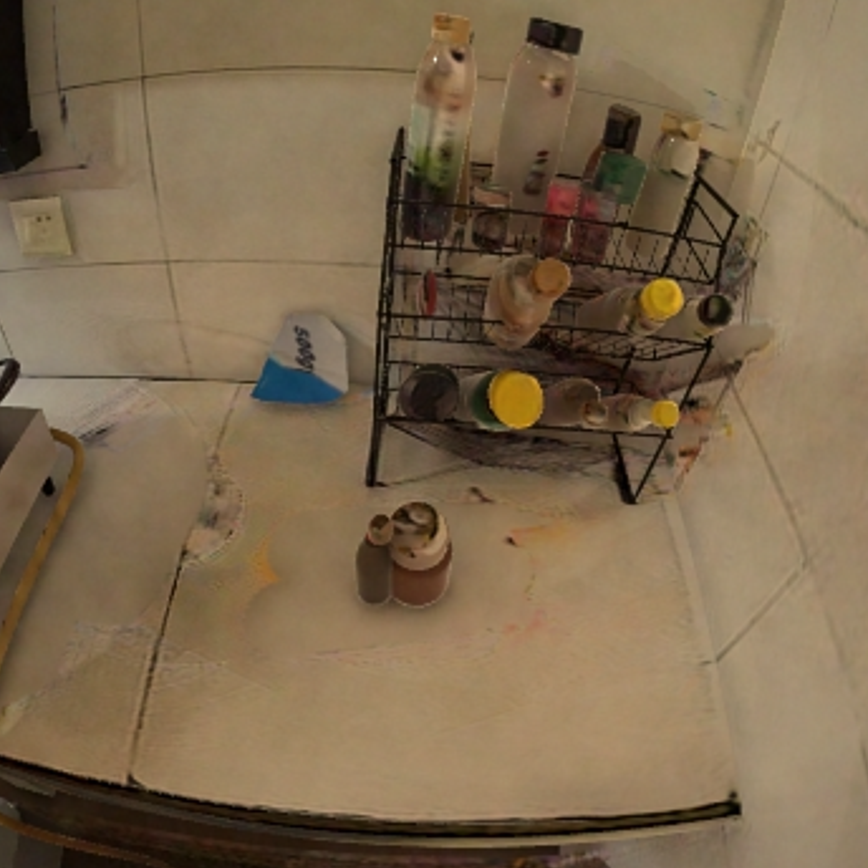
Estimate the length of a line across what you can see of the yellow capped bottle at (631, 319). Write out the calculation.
True span ≈ 5.2 cm
Edge pixels: (623, 287), (636, 338)
Span in the image = √((636 - 623)² + (338 - 287)²) = 53 px
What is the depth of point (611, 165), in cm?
50.0
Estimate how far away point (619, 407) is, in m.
0.657
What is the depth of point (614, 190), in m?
0.514
